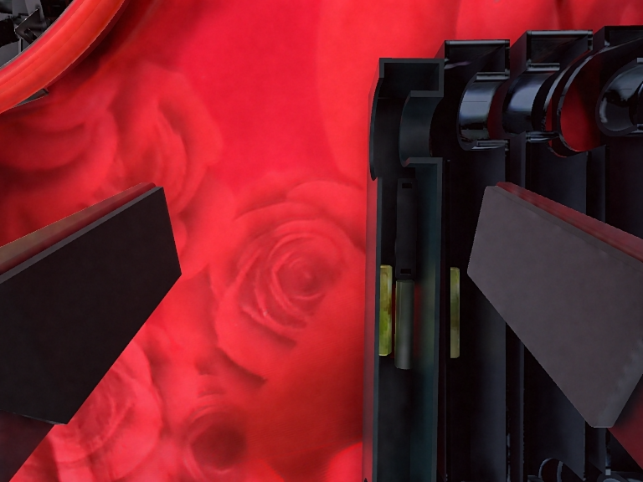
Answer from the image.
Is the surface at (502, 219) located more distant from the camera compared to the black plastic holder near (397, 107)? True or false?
False.
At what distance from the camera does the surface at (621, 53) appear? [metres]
0.125 metres.
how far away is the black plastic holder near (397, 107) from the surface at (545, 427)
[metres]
0.146 metres.
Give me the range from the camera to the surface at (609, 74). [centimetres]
13.3 centimetres.
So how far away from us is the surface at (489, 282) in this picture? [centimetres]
8.7 centimetres.
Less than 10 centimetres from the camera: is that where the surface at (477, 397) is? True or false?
False.
